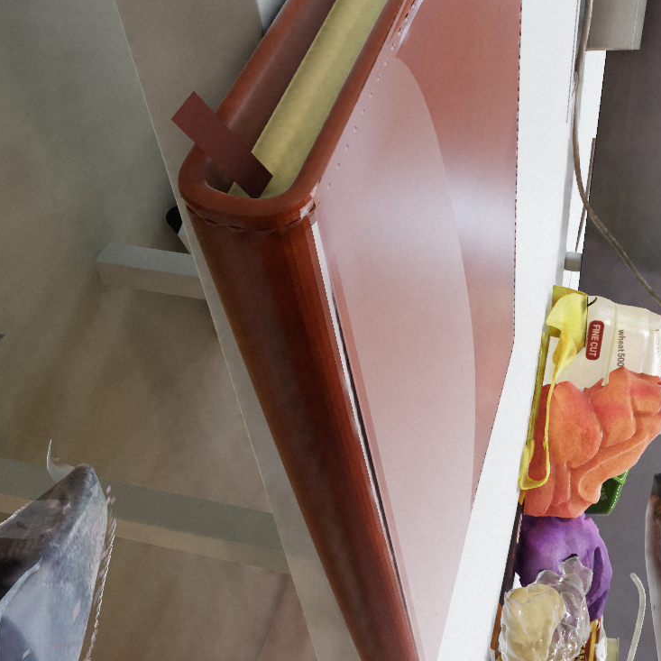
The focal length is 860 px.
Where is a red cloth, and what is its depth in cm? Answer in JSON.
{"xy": [625, 418], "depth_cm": 87.3}
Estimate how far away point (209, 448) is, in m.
1.908
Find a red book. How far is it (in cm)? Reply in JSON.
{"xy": [385, 105], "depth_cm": 12.8}
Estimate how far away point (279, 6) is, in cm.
13.5
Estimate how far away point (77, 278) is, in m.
1.338
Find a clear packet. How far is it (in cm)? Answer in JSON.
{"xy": [527, 619], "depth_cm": 77.7}
